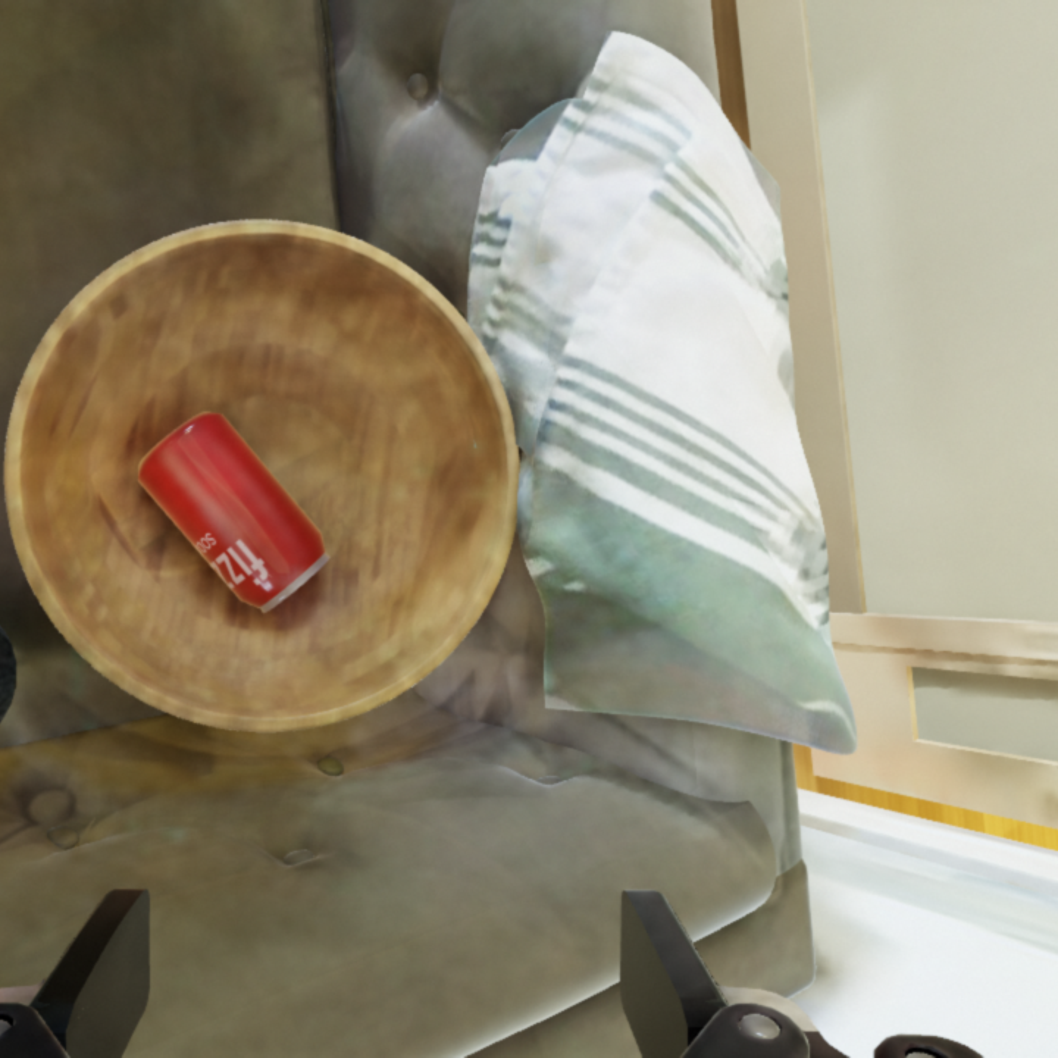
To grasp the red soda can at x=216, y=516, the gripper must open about 7 centimeters.
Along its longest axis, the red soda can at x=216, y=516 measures 12 centimeters.
